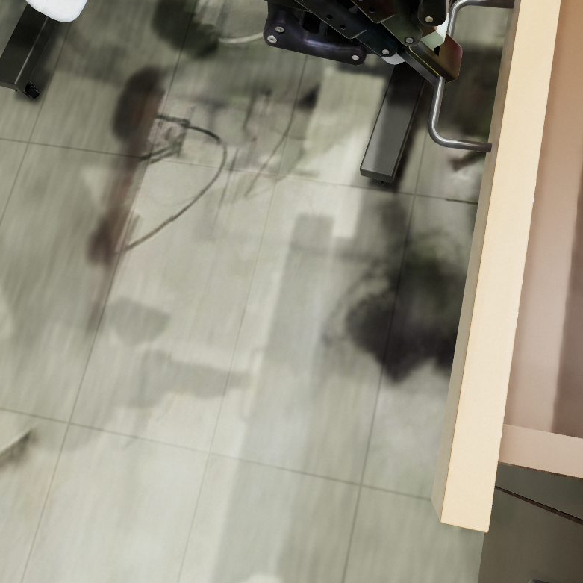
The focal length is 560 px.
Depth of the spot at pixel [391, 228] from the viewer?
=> 1171 mm
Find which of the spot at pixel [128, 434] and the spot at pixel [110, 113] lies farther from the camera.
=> the spot at pixel [110, 113]
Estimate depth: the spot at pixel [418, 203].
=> 1173 mm
